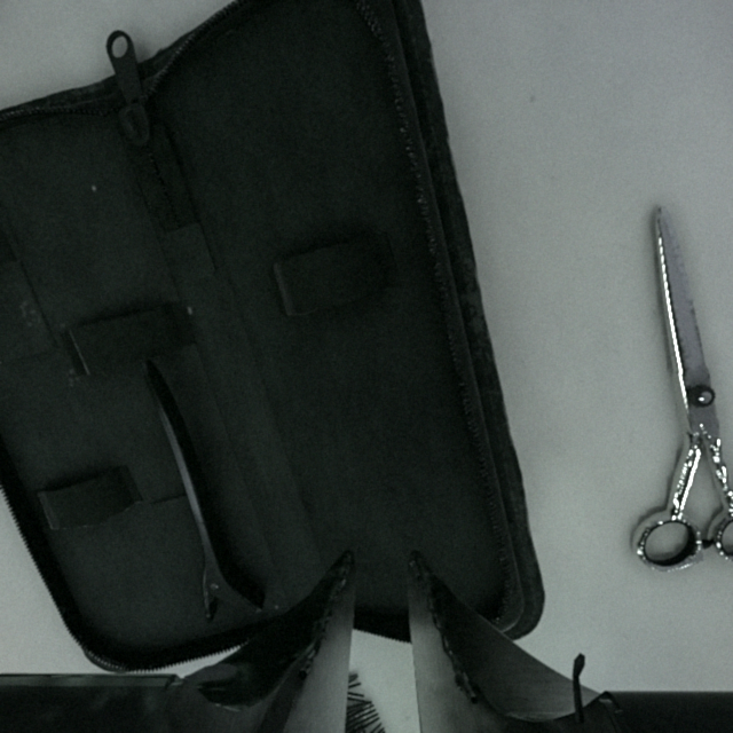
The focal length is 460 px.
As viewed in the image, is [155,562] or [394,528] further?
[155,562]

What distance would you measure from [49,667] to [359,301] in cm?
22.1

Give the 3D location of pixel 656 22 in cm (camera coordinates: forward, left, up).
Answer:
(15.8, -9.9, 11.8)

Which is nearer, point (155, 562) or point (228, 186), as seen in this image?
point (228, 186)

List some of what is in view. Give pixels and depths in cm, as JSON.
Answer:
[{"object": "hair clip", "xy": [221, 564], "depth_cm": 18.5}, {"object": "black comb", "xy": [351, 715], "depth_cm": 21.7}, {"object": "silver scissors", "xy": [684, 341], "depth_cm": 17.6}]

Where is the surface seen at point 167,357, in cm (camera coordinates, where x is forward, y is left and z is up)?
(17.7, 7.6, 0.3)

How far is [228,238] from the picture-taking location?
0.528 ft

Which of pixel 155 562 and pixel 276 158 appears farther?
pixel 155 562

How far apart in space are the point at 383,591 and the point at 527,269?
0.137 metres

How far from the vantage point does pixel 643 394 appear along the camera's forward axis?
0.615ft

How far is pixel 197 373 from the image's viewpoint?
0.586ft

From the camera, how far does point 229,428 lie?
183mm

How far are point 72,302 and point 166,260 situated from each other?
0.129ft

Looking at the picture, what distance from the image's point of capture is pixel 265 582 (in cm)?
19.9

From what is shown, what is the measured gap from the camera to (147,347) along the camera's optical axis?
16.8cm

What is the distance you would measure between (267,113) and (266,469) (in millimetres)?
126

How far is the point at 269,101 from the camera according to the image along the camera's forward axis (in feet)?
0.456

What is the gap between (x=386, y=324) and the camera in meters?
0.146
